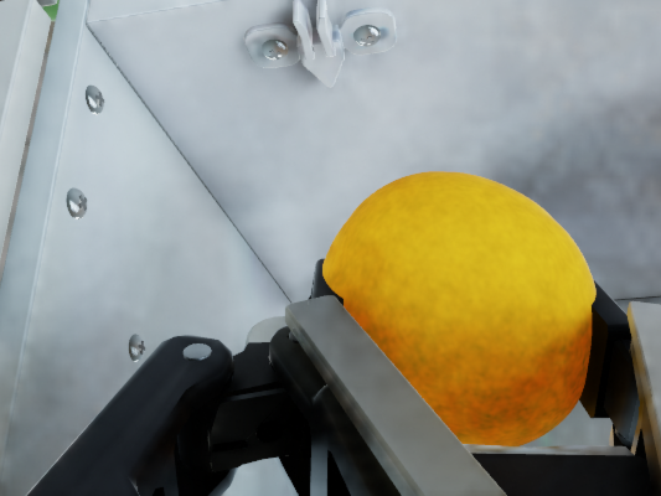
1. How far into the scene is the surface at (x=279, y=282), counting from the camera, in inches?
Roughly 13.7 in.
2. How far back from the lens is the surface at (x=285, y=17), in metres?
Estimated at 0.172 m.
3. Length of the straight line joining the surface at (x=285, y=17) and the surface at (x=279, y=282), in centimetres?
Roughly 19.4 cm in a straight line.
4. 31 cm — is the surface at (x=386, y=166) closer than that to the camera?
Yes.
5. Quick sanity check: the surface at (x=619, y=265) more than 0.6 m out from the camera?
No.
